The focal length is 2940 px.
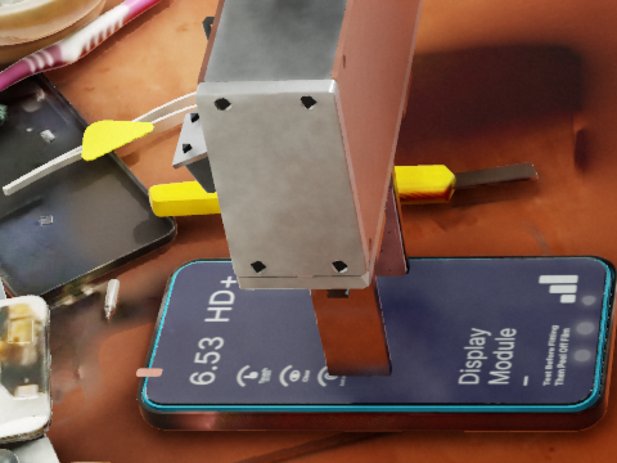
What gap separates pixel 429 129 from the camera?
3.818ft

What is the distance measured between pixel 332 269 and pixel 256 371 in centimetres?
12.9

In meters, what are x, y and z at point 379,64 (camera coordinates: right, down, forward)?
(0.023, -0.055, 0.965)

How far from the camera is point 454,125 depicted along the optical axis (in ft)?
3.82

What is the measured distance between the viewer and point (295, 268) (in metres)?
0.94

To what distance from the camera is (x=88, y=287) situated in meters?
1.13

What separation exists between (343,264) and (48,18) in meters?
0.32

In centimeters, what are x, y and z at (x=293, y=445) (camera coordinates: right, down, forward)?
(-0.5, 7.6, 104.6)

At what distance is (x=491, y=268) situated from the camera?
108.1cm

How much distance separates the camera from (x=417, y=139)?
3.806ft

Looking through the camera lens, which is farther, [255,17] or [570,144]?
[570,144]

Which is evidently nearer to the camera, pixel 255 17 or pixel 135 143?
pixel 255 17

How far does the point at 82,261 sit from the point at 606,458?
0.23 metres

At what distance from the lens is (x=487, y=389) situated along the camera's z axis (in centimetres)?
103.5

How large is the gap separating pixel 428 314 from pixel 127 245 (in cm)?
13.6

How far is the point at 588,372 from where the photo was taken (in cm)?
103.3

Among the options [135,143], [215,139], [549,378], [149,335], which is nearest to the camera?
[215,139]
